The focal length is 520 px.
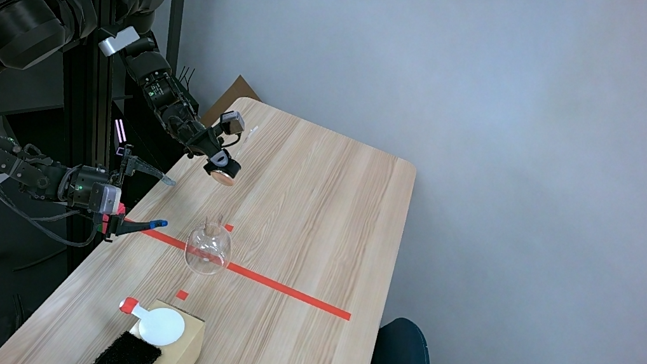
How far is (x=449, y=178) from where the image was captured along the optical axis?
1540mm

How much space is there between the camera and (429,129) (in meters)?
1.551

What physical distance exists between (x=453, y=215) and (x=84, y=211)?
1.005 m

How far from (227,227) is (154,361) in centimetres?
43.6

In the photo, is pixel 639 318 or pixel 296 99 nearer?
pixel 639 318

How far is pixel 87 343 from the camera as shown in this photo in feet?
2.965

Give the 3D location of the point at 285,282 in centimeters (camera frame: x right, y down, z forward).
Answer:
(-8.2, 21.7, 112.8)

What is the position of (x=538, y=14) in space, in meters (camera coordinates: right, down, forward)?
(0.506, -0.395, 1.232)

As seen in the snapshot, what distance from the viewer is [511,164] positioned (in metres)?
1.376

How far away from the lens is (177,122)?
109.9 centimetres

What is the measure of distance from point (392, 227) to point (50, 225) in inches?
34.91

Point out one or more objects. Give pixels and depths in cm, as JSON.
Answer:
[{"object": "white round paddle", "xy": [165, 325], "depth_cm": 85.5}, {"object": "brown cardboard box", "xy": [183, 354], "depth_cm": 82.7}, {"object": "clear round container", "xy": [209, 248], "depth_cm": 103.0}]

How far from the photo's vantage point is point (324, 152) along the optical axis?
1.540 m

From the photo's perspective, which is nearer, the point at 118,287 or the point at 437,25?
the point at 118,287

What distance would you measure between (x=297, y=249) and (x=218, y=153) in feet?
1.067

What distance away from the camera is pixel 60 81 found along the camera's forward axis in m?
2.301

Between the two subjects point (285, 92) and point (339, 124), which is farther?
point (285, 92)

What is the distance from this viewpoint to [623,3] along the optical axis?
109.1 centimetres
